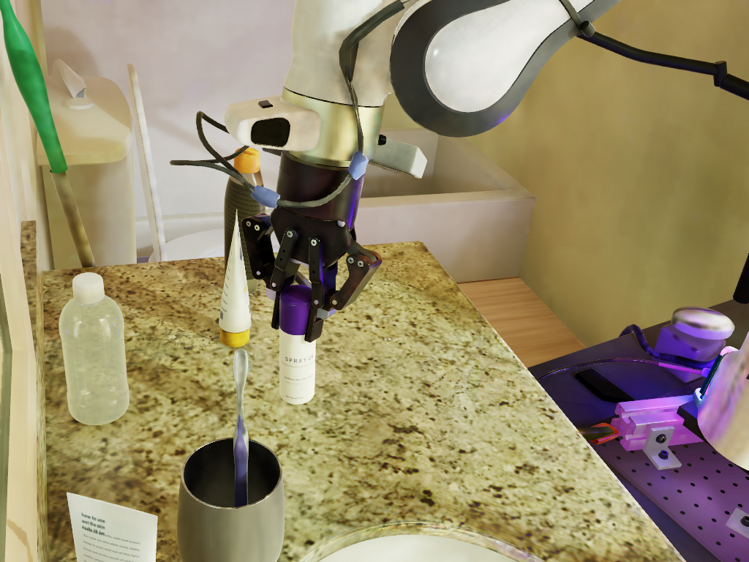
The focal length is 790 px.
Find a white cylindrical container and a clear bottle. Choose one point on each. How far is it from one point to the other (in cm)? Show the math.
White cylindrical container: at (295, 376), depth: about 76.3 cm
Clear bottle: at (100, 380), depth: about 77.2 cm
Offset in the image plane: about 19.1 cm
Depth offset = 77.2 - 76.3 = 0.9 cm
Straight-line distance = sqrt(offset in the image plane^2 + depth offset^2) = sqrt(19.1^2 + 0.9^2) = 19.1 cm
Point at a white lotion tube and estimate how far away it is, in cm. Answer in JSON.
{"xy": [237, 308], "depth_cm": 91.0}
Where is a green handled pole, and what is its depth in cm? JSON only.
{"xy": [24, 67], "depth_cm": 90.4}
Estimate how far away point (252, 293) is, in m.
1.050
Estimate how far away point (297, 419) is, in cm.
84.5
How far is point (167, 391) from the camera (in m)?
0.863
